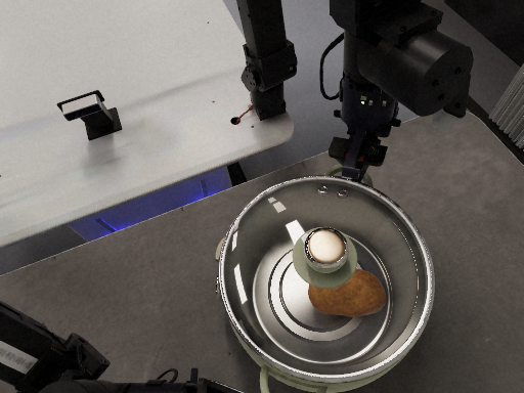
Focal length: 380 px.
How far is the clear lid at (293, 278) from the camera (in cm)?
41.3
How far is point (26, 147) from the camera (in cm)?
72.7
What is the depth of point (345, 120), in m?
0.419
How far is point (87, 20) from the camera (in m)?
0.901
